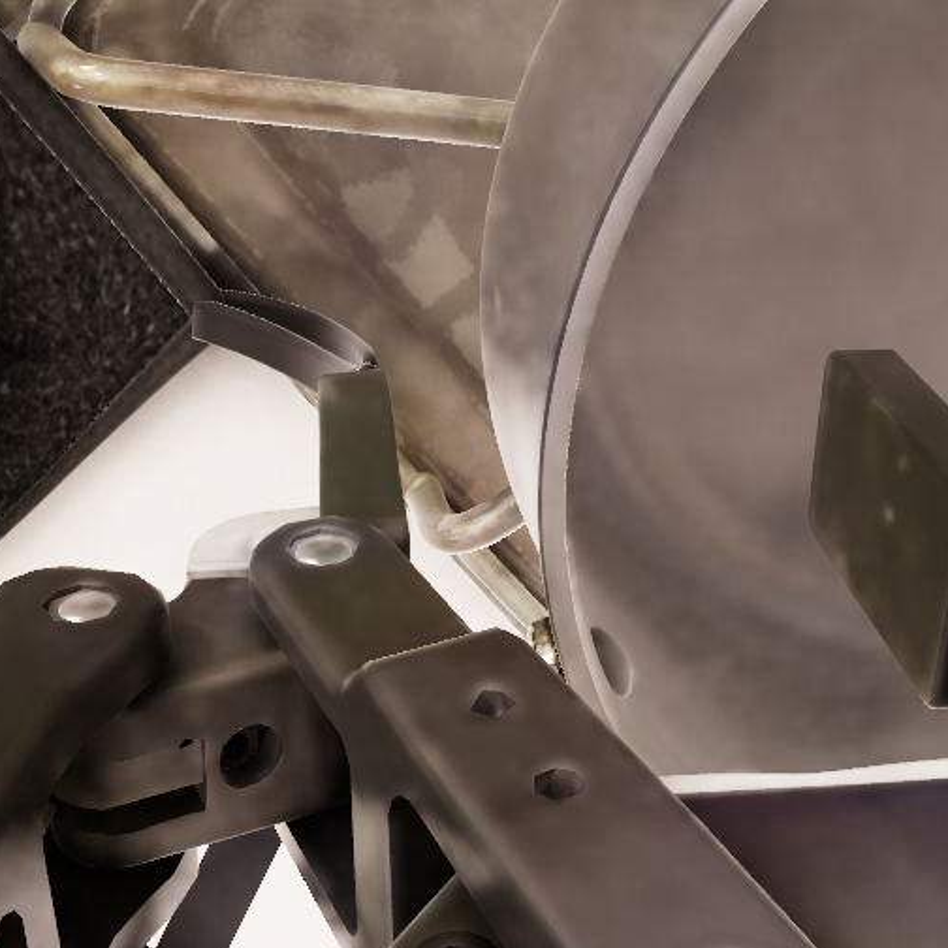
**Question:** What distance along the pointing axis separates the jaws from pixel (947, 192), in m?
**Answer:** 0.075 m

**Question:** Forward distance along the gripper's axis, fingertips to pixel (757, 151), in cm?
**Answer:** 7.5 cm

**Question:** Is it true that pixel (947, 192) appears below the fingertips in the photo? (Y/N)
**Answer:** N

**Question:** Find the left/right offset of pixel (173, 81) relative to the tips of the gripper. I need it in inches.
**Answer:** 1.9 in to the left

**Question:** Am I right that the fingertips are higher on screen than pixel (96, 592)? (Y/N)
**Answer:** Y

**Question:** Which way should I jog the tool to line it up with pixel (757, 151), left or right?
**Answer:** right

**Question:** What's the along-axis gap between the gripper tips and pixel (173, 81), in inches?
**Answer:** 3.2 in

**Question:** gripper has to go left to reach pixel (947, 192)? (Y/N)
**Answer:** N

